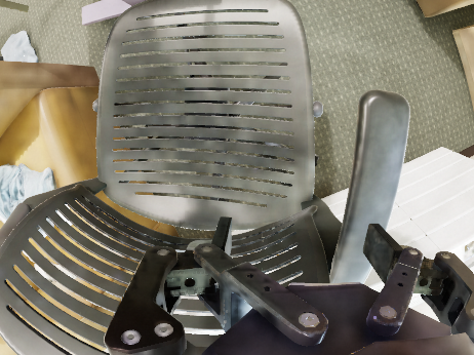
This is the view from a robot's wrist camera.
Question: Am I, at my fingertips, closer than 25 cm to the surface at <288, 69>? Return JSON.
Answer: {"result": false}

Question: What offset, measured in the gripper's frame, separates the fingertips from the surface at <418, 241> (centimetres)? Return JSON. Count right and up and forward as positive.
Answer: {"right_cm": 30.3, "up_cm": -16.7, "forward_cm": 25.1}

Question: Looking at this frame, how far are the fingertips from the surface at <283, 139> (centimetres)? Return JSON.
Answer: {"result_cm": 33.7}

